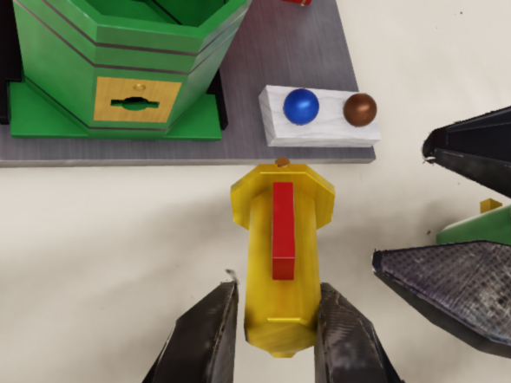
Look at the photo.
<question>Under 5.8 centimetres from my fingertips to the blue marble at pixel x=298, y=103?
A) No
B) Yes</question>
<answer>A) No</answer>
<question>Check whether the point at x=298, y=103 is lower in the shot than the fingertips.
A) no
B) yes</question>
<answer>A) no</answer>
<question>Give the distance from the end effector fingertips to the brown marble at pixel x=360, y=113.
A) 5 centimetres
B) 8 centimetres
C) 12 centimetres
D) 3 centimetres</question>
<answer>C) 12 centimetres</answer>
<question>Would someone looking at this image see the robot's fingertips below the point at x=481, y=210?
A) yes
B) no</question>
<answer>A) yes</answer>
